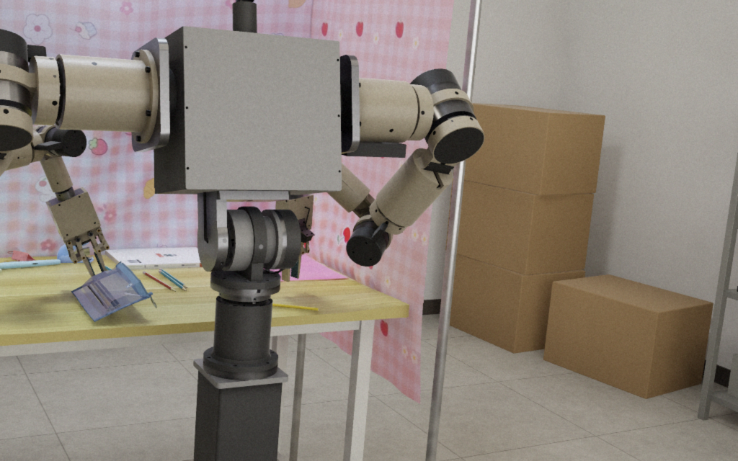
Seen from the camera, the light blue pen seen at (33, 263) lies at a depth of 2.2 m.
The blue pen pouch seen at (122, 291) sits 1.8 m from the camera.
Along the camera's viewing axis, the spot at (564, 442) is 3.3 m out.
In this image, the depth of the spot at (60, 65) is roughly 1.5 m.
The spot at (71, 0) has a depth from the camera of 2.2 m.
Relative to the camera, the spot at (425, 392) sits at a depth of 3.7 m.
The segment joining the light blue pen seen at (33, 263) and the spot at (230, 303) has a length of 0.7 m.
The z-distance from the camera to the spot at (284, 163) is 1.6 m.
